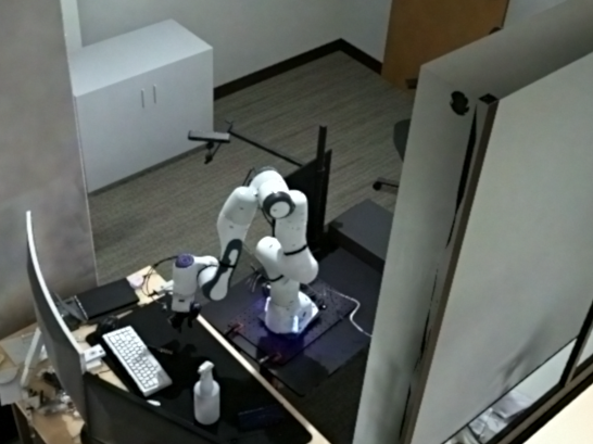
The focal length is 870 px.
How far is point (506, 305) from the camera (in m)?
2.489
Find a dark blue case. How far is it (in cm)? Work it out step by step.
Position in the image: (256, 415)
Edge pixels: (238, 422), (284, 411)
Size in the image = sqrt((284 - 238)^2 + (422 - 411)^2) = 47 px
Real size ≈ 17.1 cm
Depth = focal length * real size / size in the image = 870 * 17.1 / 47 = 316.5 cm
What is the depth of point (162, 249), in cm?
481.8
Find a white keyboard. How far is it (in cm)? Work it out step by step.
Position in the image: (125, 351)
Edge pixels: (125, 368), (148, 351)
Size in the image = sqrt((148 - 125)^2 + (368 - 351)^2) = 29 px
Real size ≈ 11.3 cm
Depth = focal length * real size / size in the image = 870 * 11.3 / 29 = 339.0 cm
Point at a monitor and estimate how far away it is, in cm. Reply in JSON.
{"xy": [147, 433], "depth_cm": 263.7}
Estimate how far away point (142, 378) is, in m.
3.159
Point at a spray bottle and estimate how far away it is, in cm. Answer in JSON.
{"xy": [205, 400], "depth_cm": 297.6}
